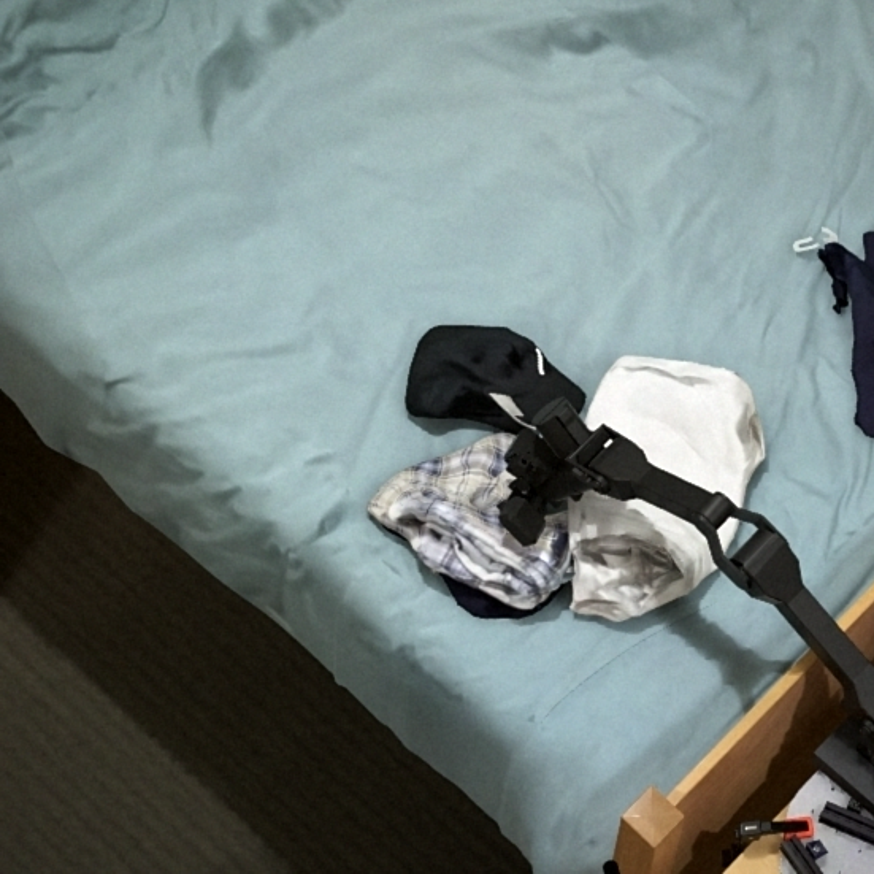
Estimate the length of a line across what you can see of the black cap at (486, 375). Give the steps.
Real size ≈ 25.3 cm
Endpoints: (411, 363), (585, 392)
Apparent size = √((585 - 411)² + (392 - 363)²) = 176 px
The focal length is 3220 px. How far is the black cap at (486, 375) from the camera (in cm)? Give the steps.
Distance = focal length · real size / apparent size = 3220 · 25.3 / 176 = 462.9 cm
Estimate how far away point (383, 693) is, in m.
4.585
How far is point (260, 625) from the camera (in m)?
5.314
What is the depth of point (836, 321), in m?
4.687
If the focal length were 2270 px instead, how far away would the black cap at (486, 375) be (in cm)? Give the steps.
Distance = focal length · real size / apparent size = 2270 · 25.3 / 176 = 326.3 cm
